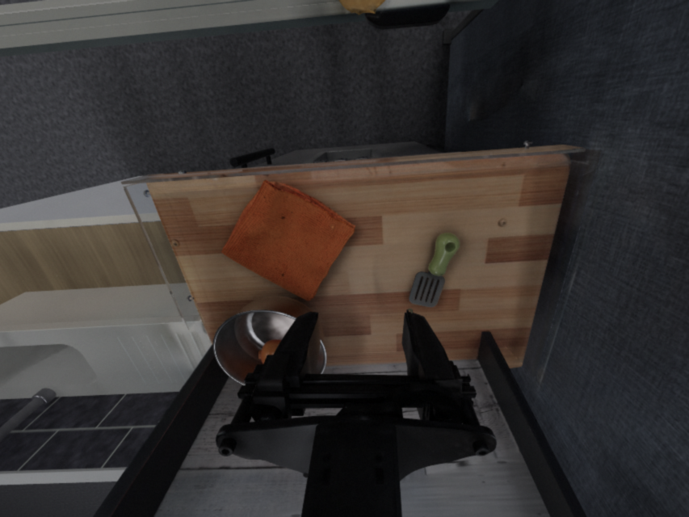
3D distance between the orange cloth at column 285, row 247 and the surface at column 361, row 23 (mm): 699
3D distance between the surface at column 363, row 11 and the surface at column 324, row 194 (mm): 140
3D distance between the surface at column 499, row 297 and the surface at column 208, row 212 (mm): 326
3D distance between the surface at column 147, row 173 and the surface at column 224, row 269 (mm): 789
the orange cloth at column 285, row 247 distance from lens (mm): 286
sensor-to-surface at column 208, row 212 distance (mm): 286
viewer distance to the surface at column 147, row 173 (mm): 891
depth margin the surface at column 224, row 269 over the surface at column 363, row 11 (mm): 114
